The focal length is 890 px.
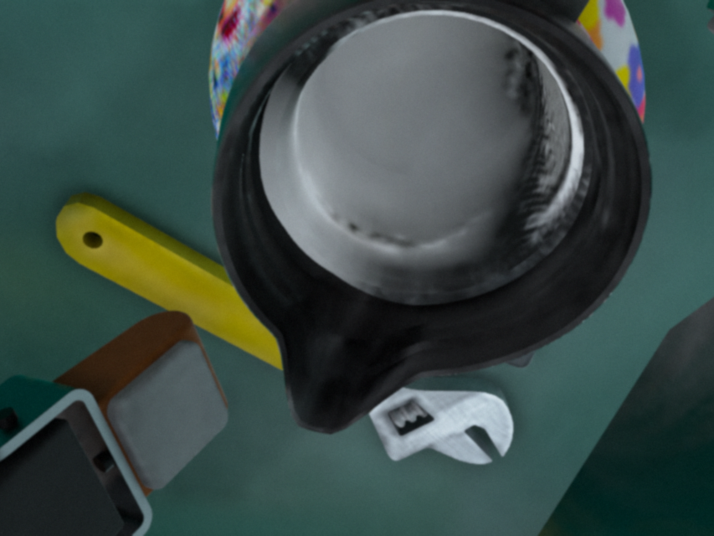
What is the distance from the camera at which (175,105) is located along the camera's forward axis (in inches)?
12.17

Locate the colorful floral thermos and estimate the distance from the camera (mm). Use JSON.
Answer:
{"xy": [385, 346], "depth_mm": 217}

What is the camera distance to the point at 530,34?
18.7 centimetres

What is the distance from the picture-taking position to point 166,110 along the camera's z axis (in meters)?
0.310

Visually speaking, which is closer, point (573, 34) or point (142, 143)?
point (573, 34)

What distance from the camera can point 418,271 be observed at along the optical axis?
0.227m

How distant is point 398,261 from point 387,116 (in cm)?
5.1

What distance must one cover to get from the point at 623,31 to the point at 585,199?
1.56 inches

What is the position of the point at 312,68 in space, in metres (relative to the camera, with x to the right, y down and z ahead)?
(-0.010, -0.043, 0.194)

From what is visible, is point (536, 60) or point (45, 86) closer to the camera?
point (536, 60)

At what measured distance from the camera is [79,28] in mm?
297

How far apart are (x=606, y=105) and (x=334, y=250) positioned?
0.247 ft

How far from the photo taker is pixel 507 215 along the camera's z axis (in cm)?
23.4

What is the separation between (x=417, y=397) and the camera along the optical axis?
0.358m

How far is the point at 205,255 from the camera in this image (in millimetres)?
339

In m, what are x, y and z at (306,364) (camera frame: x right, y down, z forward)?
(-0.012, 0.023, 0.214)

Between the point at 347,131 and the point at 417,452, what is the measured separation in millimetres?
175
